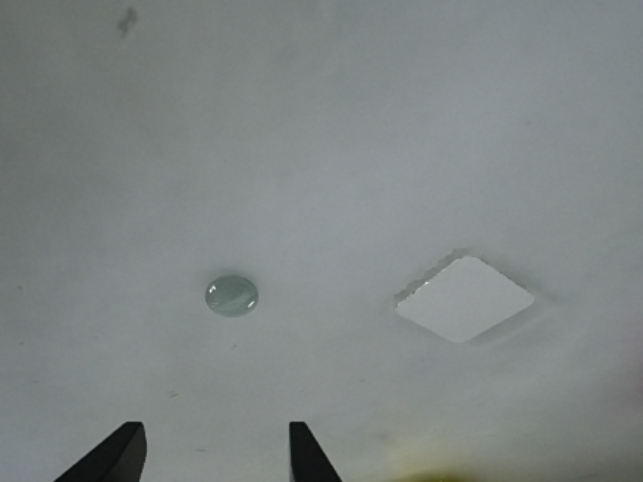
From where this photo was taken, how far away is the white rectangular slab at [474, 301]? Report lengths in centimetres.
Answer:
Approx. 14.8 centimetres
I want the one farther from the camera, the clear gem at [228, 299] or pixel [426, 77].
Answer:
The clear gem at [228, 299]
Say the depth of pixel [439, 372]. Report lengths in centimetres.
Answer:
Approx. 18.5 centimetres
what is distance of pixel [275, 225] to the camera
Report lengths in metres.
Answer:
Approx. 0.118 metres
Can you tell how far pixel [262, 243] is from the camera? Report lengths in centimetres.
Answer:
Approx. 12.3 centimetres
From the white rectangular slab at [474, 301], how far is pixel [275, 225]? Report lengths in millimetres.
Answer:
Approx. 79 millimetres
